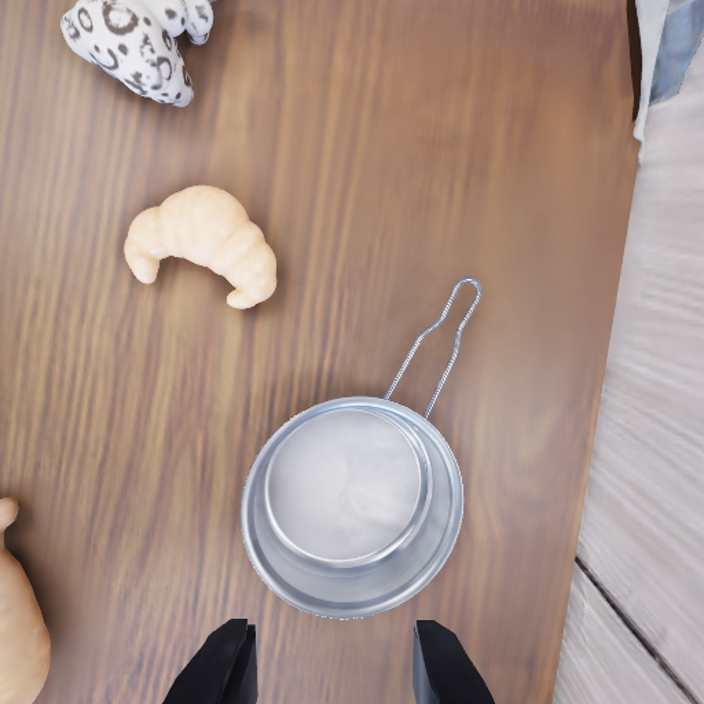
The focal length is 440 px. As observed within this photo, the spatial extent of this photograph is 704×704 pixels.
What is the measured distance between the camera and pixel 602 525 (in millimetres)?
232

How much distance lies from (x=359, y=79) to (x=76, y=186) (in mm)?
141

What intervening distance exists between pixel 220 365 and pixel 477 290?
125 mm

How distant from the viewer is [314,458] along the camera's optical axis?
221 millimetres

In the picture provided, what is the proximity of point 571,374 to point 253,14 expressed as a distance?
24.0cm

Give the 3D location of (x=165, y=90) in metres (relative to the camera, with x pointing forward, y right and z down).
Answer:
(0.183, -0.077, -0.108)

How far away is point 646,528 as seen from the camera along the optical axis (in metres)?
0.206

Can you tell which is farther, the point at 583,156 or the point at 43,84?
the point at 583,156

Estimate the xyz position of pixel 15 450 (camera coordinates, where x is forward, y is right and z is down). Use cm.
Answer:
(19.9, -15.1, 4.4)

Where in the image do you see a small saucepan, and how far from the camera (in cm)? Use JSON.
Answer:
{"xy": [374, 502], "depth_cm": 22.7}

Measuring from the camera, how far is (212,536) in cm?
21.5

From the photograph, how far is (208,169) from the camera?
207mm

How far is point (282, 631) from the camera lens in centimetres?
22.3

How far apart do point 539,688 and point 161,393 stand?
0.857ft

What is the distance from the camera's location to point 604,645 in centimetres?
22.1

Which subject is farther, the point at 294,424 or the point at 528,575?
the point at 528,575

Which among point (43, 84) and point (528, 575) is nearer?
point (43, 84)

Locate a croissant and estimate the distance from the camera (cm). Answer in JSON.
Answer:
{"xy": [206, 215], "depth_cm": 18.1}

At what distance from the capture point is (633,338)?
9.05 inches
